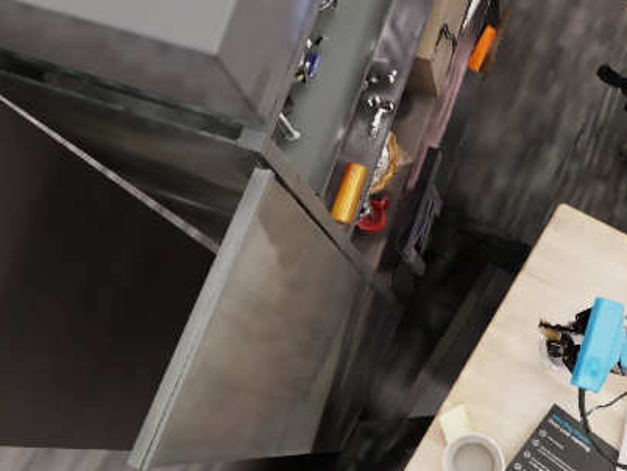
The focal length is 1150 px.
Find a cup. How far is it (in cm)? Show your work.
Position in the image: (482, 457)
Edge pixels: (443, 463), (505, 463)
Size in pixels = 505 - 443 = 62 px
Physical size ≈ 10.3 cm
Depth = focal length * physical size / size in pixels = 1150 * 10.3 / 62 = 191.0 cm
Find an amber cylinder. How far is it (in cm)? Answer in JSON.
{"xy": [340, 208], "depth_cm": 203.9}
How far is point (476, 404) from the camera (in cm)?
207.0
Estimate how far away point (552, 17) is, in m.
3.16
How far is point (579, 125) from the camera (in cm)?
307.9
